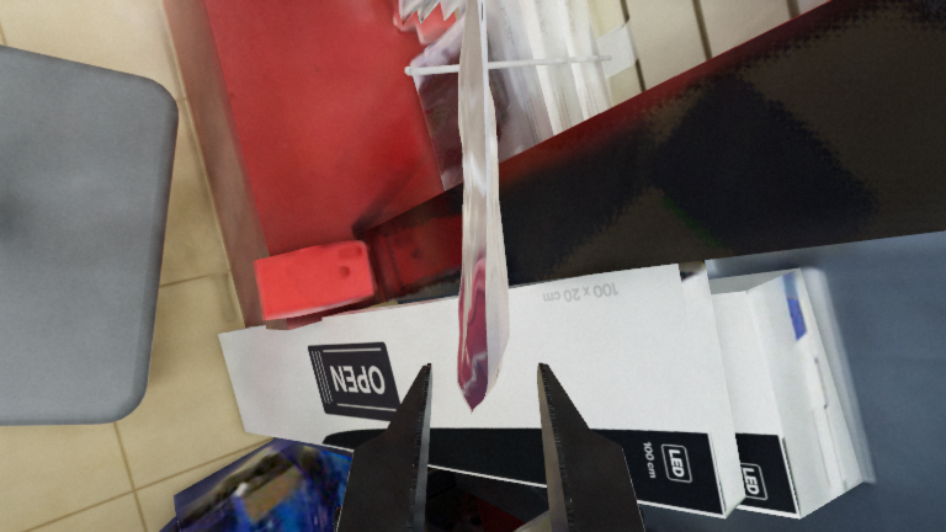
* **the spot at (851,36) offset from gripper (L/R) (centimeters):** 17.5 right
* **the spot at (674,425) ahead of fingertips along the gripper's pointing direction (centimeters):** 23.1
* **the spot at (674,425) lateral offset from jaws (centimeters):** 16.3 right
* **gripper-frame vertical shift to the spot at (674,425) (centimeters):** 26.5 down
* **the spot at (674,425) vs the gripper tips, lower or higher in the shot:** lower
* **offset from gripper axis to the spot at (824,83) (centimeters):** 17.1 right; 2.7 up
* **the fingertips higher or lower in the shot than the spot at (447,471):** higher
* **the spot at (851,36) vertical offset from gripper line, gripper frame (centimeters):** 4.9 up
